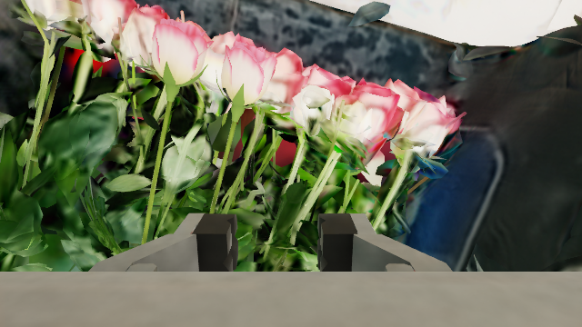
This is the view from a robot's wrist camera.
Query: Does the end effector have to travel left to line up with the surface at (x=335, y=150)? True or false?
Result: False
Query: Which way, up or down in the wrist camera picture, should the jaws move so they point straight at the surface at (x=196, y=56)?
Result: up
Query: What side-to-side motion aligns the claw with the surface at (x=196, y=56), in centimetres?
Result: 6.3 left
